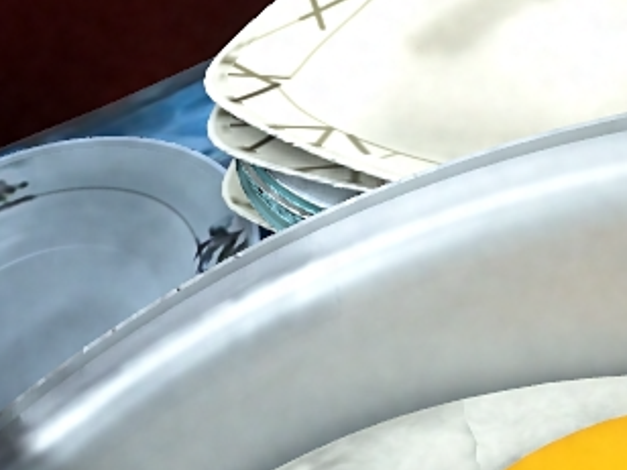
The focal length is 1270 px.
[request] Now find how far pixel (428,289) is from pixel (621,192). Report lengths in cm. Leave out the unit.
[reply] 5.9
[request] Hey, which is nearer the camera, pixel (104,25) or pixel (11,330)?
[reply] pixel (11,330)
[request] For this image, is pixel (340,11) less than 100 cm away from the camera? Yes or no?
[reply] Yes
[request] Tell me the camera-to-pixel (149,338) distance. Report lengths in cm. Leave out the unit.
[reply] 34.8
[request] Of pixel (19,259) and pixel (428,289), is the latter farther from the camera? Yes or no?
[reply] No
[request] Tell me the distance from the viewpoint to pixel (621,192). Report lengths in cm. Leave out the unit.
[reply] 32.7
